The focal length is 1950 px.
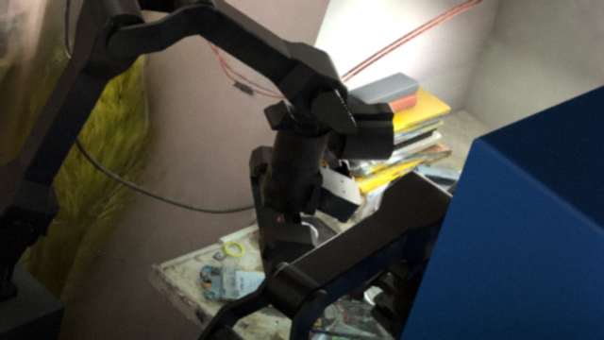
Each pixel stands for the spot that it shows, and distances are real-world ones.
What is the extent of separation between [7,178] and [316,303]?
21.83 inches

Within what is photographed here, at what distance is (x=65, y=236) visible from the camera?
2.561 meters

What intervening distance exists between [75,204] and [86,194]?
1.9cm

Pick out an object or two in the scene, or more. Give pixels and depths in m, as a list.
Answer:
- dark grey cable (201, 210): 2.416 m
- salmon-pink rectangular block (409, 102): 2.429 m

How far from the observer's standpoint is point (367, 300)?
231.6 centimetres

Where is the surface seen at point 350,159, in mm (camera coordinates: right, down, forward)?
(55, -12, 2197)

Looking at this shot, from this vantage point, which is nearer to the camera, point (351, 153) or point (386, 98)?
point (351, 153)

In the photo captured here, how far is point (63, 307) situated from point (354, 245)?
571mm

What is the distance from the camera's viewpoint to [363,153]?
219.0 centimetres

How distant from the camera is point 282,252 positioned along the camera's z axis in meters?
2.164

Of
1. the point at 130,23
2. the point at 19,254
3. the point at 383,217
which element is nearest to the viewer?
the point at 383,217

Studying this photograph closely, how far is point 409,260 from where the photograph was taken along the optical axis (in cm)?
178.7

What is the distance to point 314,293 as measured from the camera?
1672mm

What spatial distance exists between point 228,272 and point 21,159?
327 millimetres

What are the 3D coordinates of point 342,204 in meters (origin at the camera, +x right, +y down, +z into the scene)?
(0.046, 0.039, 2.220)

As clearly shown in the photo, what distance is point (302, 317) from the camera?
5.477ft

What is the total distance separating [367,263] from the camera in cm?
172.8

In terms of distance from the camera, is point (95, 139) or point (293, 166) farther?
point (95, 139)
